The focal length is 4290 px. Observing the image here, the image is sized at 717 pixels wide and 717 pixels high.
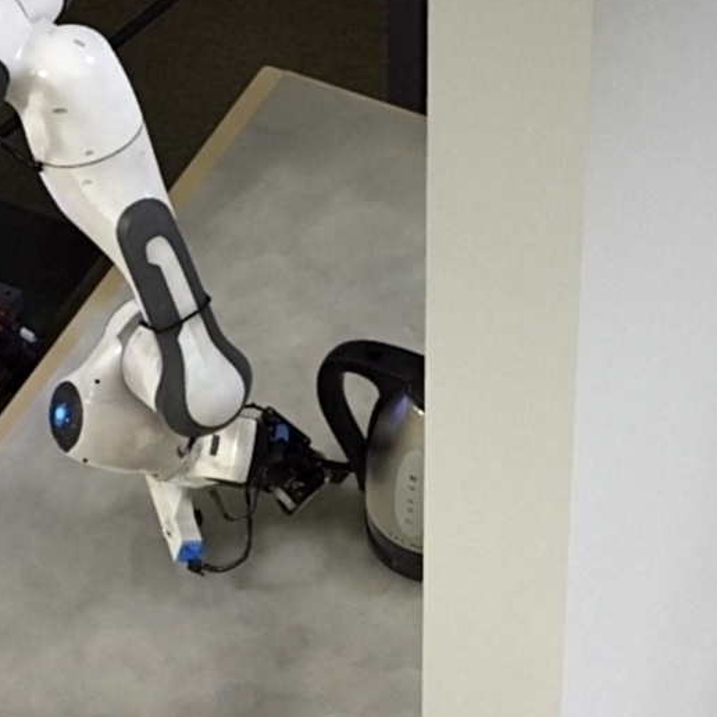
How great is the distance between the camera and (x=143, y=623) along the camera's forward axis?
431.6 cm

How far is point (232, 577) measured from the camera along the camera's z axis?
4359 mm

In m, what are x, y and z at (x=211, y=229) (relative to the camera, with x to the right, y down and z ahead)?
(-0.161, -0.141, 4.714)

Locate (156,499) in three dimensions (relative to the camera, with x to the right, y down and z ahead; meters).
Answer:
(-0.206, 0.144, 4.373)

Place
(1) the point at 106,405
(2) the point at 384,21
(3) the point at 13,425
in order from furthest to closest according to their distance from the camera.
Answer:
1. (2) the point at 384,21
2. (3) the point at 13,425
3. (1) the point at 106,405

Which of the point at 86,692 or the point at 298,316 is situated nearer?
the point at 86,692

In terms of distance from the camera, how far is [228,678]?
13.993 ft

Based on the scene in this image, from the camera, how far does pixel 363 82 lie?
600.7 centimetres

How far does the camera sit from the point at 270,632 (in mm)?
4307

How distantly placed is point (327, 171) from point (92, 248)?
10.91 inches

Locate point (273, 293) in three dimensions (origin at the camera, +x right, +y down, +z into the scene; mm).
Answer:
(-93, -70, 4644)

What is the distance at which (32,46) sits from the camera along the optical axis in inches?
158.54

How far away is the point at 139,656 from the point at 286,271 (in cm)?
56.6

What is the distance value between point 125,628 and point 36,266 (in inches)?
22.02

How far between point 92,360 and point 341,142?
687mm

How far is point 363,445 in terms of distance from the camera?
438.0 cm

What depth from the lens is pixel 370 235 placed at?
15.442ft

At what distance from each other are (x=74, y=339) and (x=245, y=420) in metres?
0.410

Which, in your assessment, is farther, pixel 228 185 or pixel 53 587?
pixel 228 185

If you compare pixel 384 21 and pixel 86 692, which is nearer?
pixel 86 692

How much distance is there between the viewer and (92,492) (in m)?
4.441

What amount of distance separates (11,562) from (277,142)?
26.80 inches

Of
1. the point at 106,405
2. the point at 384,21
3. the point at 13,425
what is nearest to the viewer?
the point at 106,405
